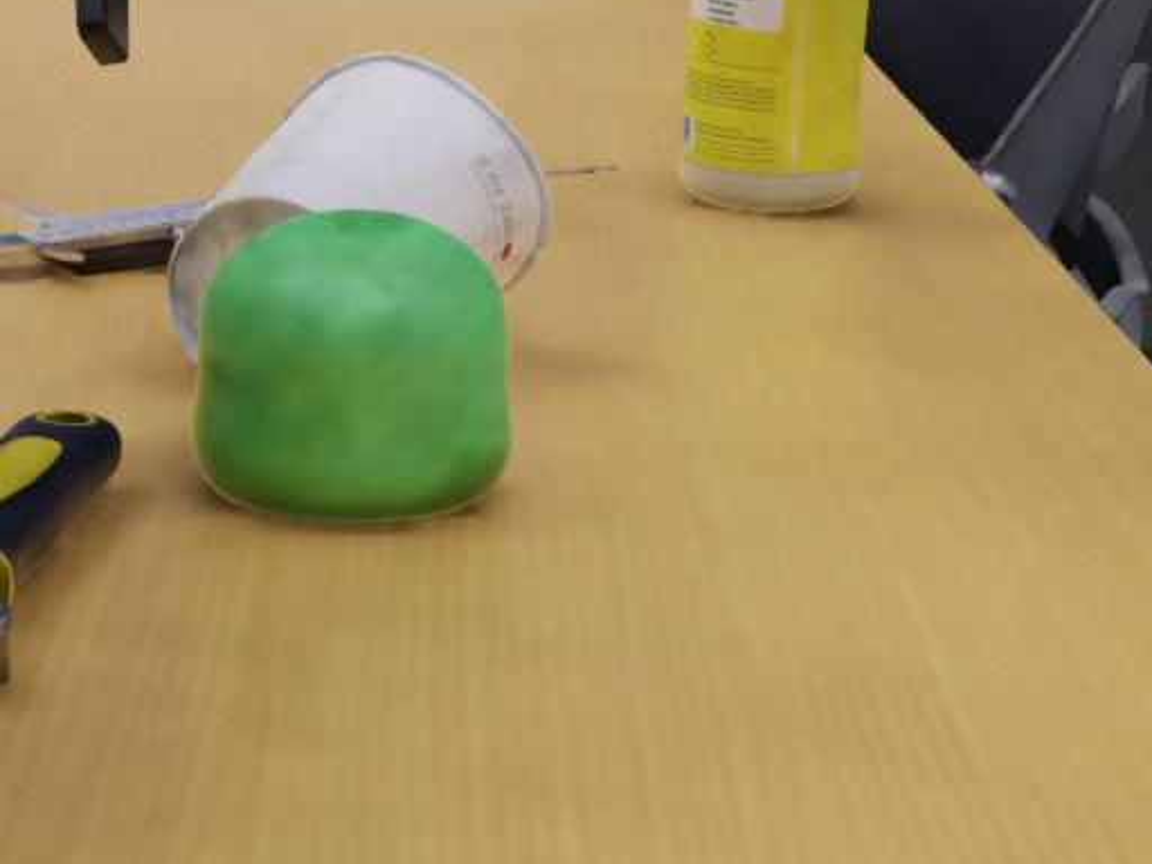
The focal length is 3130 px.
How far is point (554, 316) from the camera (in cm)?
100.1
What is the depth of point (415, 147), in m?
0.910
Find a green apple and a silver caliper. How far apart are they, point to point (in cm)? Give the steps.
Green apple: pixel (392, 347), depth ~ 76.0 cm
Silver caliper: pixel (151, 228), depth ~ 102.3 cm
Offset across the image ~ 12.3 cm
Depth offset = 102.3 - 76.0 = 26.3 cm
Distance = sqrt(offset across the image**2 + depth offset**2) = sqrt(12.3**2 + 26.3**2) = 29.0 cm
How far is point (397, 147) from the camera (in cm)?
90.4
